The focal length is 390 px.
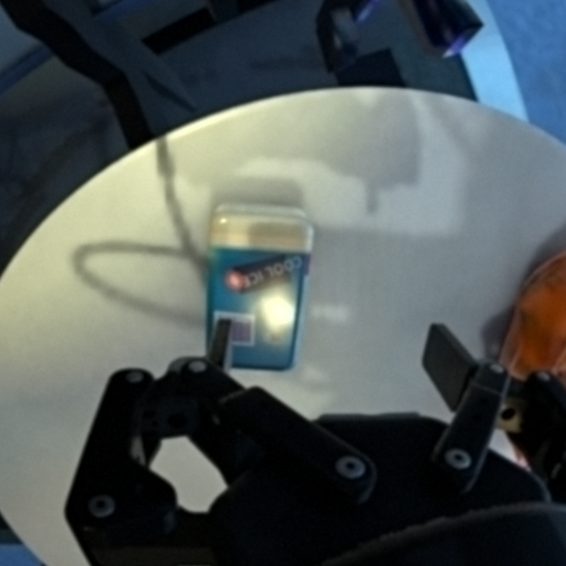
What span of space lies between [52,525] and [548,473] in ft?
1.67

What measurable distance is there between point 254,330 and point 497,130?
0.22 metres

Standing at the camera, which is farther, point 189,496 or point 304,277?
point 189,496

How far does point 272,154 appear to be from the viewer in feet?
0.76

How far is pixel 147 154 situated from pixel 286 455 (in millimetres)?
208

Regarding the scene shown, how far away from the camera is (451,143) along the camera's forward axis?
0.23 meters

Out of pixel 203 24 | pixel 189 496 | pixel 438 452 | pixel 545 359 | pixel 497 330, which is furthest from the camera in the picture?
pixel 203 24

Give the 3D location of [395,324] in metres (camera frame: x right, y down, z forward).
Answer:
(0.084, 0.031, 0.278)

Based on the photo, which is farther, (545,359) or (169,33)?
(169,33)

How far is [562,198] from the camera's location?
25.2 cm

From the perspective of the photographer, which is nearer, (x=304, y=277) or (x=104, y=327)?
(x=304, y=277)

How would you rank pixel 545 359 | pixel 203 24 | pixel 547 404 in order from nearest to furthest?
pixel 547 404 < pixel 545 359 < pixel 203 24

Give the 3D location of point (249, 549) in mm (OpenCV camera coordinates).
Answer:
(-5, 48, 59)

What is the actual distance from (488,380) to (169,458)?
28.9 centimetres

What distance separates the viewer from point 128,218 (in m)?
0.24

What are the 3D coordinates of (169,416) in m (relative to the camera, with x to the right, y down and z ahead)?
(-0.033, 0.039, 0.106)

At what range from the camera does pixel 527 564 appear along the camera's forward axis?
31 mm

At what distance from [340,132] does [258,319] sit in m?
0.13

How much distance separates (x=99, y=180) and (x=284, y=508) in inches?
9.01

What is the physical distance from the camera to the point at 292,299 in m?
0.22

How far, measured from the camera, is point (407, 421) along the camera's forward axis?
97 millimetres

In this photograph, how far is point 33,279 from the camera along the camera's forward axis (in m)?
0.25

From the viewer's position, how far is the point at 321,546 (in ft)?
0.20
